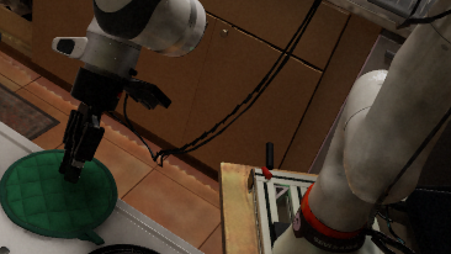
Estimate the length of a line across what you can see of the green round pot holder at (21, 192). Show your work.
True span ≈ 19.3 cm
Edges: (1, 178), (113, 209)
Span in the image = √((113 − 1)² + (209 − 178)²) = 116 px
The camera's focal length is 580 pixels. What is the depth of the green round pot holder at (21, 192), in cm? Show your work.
Distance = focal length × true span ÷ span in the image = 580 × 19.3 ÷ 116 = 96.5 cm
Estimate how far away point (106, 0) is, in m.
0.732
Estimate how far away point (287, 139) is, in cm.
200.5
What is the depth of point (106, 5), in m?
0.733
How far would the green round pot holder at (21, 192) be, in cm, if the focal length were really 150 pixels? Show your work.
Distance = focal length × true span ÷ span in the image = 150 × 19.3 ÷ 116 = 25.0 cm
